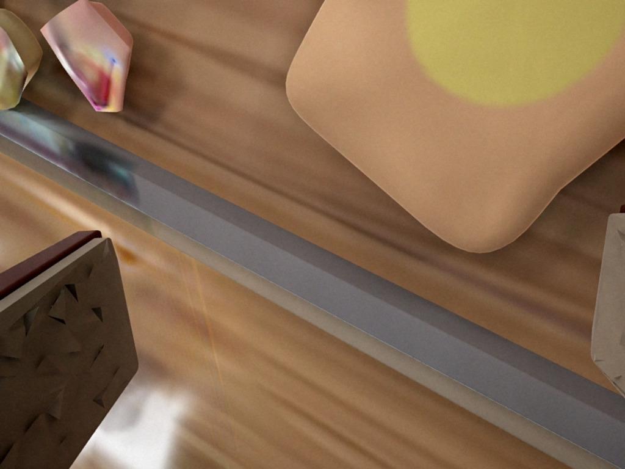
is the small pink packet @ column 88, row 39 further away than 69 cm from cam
No.
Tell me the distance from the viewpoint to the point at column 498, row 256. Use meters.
Approx. 0.26 m.
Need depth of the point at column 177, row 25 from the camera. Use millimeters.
Approx. 302 mm.
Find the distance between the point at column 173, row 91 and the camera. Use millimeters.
Approx. 317 mm.
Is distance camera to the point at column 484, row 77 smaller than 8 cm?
No.
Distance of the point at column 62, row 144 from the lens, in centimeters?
Approx. 33 cm.
